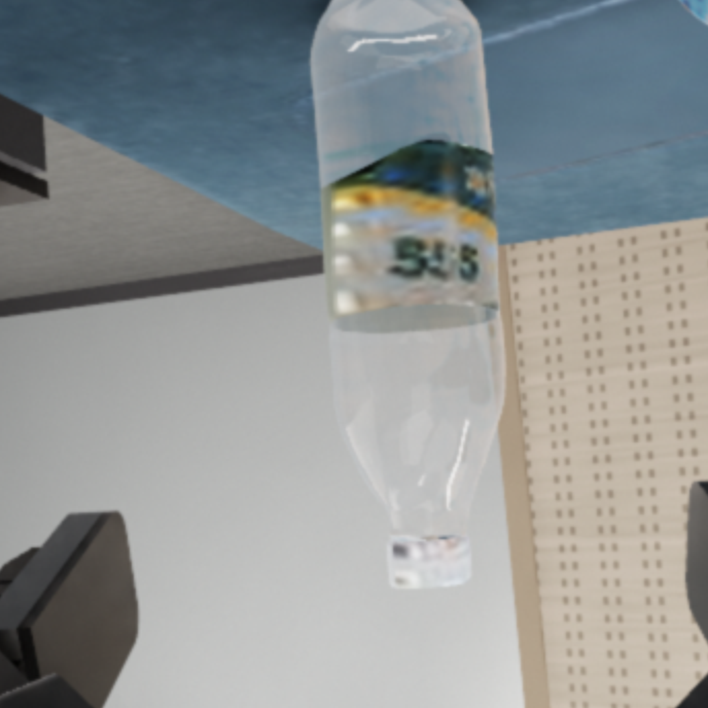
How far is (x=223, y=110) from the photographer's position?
1.668 feet

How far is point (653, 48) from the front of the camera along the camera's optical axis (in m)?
0.454

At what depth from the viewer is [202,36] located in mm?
426

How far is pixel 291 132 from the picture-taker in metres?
0.545

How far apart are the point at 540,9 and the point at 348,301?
0.505 ft

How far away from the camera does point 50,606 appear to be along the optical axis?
120mm

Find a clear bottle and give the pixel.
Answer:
(437, 307)

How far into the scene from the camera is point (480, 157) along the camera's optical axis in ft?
1.212

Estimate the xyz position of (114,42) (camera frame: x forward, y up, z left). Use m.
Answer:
(0.429, 0.127, 0.097)

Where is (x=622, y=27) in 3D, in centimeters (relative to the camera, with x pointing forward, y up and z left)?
(43.2, 14.1, -11.7)

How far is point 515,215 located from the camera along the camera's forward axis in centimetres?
74.3

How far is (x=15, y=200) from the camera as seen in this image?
0.613 m
